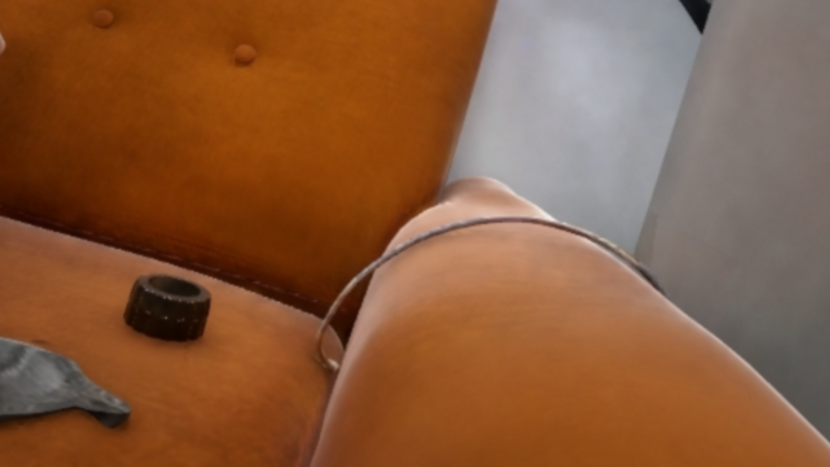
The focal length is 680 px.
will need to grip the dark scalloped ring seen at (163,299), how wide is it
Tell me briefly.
Maybe 5.9 cm.

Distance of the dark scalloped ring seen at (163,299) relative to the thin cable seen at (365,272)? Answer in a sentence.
It's about 15.2 cm.

